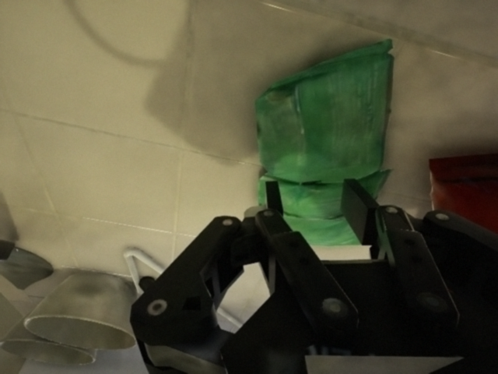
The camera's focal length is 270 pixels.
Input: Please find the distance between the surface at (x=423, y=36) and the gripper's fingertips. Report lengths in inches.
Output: 4.0 inches
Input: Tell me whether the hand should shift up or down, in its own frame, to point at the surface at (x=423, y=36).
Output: up
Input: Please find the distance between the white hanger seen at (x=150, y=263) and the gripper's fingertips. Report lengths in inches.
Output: 8.6 inches
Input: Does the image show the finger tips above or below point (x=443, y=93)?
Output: below
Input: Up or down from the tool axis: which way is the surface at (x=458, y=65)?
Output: up
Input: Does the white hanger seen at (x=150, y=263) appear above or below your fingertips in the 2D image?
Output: below
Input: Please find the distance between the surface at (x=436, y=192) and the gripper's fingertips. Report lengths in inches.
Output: 3.7 inches
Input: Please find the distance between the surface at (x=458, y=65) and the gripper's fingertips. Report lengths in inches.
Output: 4.2 inches
